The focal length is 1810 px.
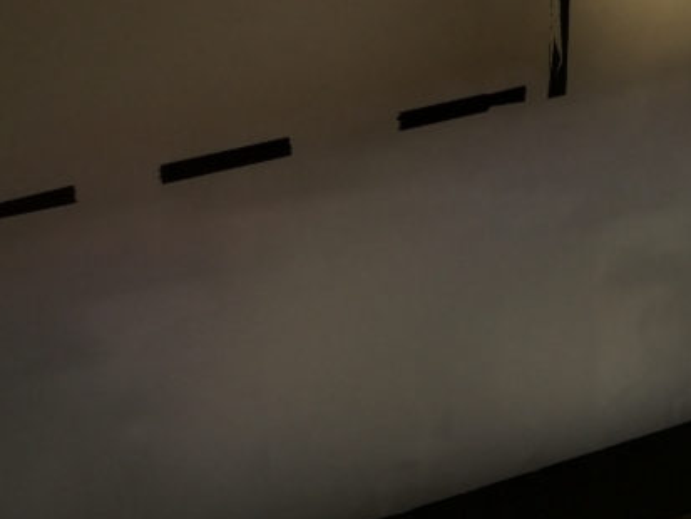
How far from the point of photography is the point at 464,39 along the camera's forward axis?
3.810 feet

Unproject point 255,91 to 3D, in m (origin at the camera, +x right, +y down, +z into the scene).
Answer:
(-0.055, -0.104, 1.123)

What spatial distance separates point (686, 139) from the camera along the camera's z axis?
1279 millimetres

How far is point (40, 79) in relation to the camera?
41.92 inches

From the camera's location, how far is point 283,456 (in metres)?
1.286

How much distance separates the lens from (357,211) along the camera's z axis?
120.0 centimetres

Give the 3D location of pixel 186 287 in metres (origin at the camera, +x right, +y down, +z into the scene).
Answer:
(-0.101, 0.018, 1.179)

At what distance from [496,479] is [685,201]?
260mm

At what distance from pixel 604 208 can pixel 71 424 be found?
0.398 meters

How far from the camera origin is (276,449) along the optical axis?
1.281m

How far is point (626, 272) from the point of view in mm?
1323

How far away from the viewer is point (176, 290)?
1178 millimetres

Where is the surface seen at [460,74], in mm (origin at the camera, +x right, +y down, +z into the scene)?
(75, -121, 1175)

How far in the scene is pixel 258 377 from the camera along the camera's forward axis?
1.241 metres
